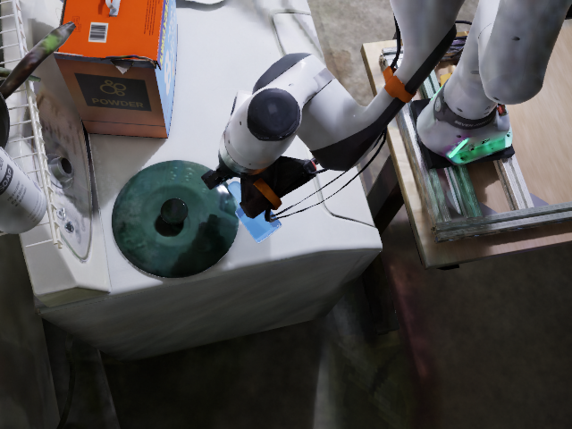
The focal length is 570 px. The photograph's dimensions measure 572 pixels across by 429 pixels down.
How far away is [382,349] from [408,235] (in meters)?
0.44

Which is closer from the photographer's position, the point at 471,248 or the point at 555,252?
the point at 471,248

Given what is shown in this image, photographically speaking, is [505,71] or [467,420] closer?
[505,71]

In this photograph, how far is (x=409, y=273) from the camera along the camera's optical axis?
212.8 centimetres

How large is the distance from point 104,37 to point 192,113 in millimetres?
296

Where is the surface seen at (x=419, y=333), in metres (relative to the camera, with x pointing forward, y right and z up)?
(2.054, 0.478, -0.427)

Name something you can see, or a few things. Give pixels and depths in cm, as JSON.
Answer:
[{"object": "green pot lid", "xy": [193, 237], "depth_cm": 110.7}, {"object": "dark utensil", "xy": [20, 74], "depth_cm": 82.1}]

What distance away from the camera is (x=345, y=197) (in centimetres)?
123.1

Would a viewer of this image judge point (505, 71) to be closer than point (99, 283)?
Yes

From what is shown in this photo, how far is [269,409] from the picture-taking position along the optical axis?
1.92m

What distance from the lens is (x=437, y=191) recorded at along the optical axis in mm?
1300

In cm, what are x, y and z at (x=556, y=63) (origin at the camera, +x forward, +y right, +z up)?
(150.7, 70.9, 39.7)

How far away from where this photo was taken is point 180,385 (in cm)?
192.3

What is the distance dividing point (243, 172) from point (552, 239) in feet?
2.70

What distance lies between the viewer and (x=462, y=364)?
2.03 m

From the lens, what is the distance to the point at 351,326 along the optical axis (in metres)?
2.04

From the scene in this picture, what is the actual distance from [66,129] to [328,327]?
48.17 inches

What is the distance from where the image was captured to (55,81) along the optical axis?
3.724 feet
